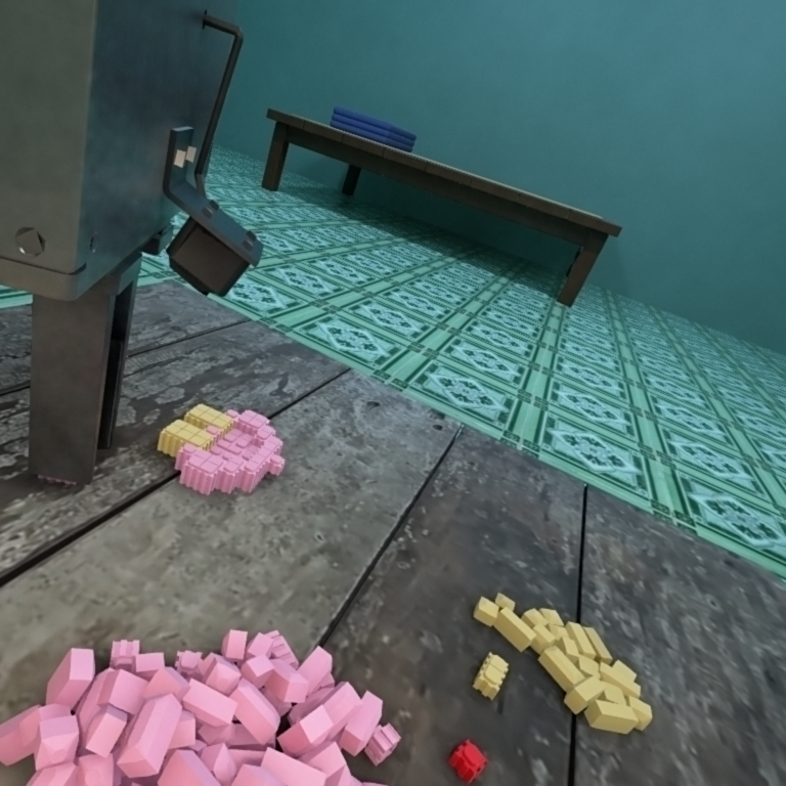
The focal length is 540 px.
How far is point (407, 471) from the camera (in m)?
0.31
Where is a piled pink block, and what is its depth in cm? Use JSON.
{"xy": [52, 750], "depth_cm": 11.9}
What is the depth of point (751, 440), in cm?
162.1
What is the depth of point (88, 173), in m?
0.10
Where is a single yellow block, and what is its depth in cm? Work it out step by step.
Location: (493, 665)
Edge pixels: (482, 693), (500, 657)
Apparent size = √((500 − 482)² + (693 − 657)²) = 40 px
Physical size ≈ 1.5 cm
Distance from the camera = focal length × physical size / apparent size = 540 × 1.5 / 40 = 20.2 cm
